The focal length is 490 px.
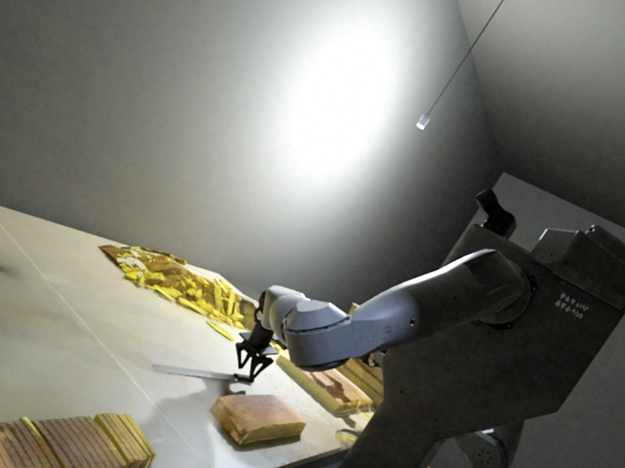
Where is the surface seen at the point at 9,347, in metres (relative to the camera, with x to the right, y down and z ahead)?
(-0.530, 0.199, 0.860)

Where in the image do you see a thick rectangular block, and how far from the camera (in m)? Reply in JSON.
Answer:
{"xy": [256, 420], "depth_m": 1.070}

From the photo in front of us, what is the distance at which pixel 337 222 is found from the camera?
119.43 inches

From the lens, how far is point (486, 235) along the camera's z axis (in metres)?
1.209

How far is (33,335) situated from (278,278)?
76.33 inches

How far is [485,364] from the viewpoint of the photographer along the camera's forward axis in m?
1.133

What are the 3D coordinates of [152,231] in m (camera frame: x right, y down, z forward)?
(-0.639, -0.009, 1.969)

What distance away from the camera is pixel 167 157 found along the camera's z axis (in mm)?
1846

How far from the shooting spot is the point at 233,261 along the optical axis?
245.4 cm

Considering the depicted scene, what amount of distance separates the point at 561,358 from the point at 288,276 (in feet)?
6.485

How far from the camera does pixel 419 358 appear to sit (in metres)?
1.203

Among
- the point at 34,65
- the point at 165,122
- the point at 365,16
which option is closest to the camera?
the point at 34,65

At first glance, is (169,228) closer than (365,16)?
Yes

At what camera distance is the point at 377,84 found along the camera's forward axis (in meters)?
2.614

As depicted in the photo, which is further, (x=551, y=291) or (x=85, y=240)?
(x=85, y=240)

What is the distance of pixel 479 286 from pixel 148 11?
4.179 feet

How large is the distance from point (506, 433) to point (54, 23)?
1.673 meters

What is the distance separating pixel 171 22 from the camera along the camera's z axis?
1599mm
